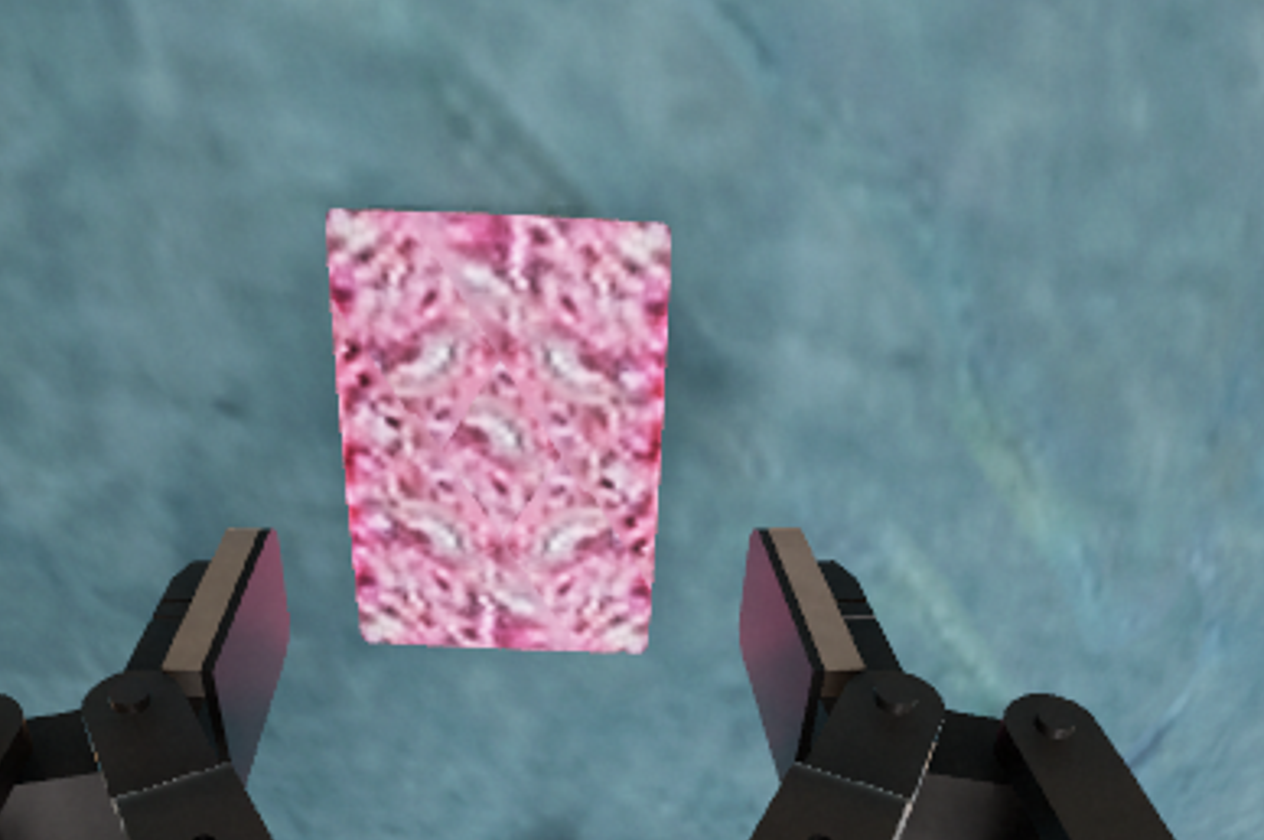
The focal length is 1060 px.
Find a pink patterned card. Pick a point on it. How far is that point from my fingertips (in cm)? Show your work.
Where the fingertips would meet: at (514, 579), depth ~ 15.8 cm
Pink patterned card: at (483, 356), depth ~ 18.1 cm
Forward = object depth - fingertip depth = 18.1 - 15.8 = 2.3 cm
Right of the fingertips ~ -0.5 cm
Down from the fingertips ~ -3.5 cm
Straight-line distance = sqrt(forward**2 + right**2 + down**2) = sqrt(2.3**2 + (-0.5)**2 + (-3.5)**2) = 4.2 cm
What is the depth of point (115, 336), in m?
0.18
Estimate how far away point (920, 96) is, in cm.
16.1
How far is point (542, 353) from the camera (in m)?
0.18
